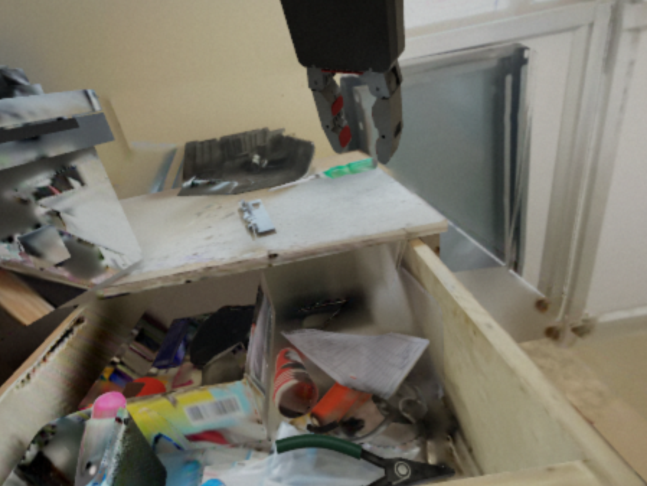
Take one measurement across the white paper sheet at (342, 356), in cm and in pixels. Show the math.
Real size ~ 14.1 cm
Opposite edges: (295, 347), (410, 370)
Size in the image = sqrt((410 - 295)**2 + (370 - 347)**2) = 117 px
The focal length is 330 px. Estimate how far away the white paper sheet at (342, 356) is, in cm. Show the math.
Depth = focal length * real size / size in the image = 330 * 14.1 / 117 = 39.8 cm
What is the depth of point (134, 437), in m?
0.288
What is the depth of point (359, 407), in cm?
35.4
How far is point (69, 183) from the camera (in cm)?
33.6
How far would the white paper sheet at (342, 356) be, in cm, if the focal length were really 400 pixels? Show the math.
Depth = focal length * real size / size in the image = 400 * 14.1 / 117 = 48.2 cm
